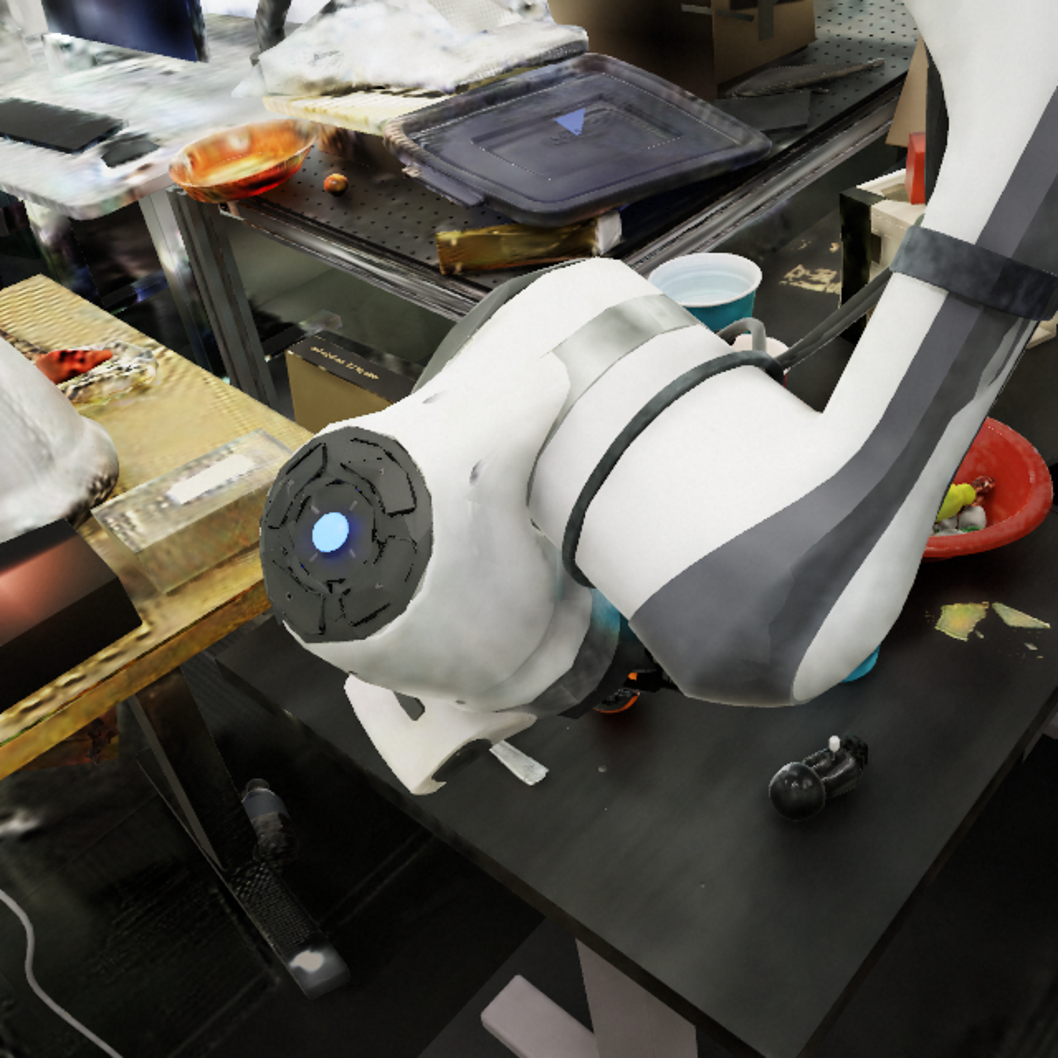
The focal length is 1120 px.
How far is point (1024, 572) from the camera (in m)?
0.793
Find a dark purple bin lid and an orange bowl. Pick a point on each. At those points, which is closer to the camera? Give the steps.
Dark purple bin lid: at (622, 103), depth: about 126.1 cm
Orange bowl: at (280, 147), depth: about 141.2 cm
Depths: 126.1 < 141.2
Answer: dark purple bin lid
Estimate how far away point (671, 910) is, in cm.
62.3
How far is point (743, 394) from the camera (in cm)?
35.9
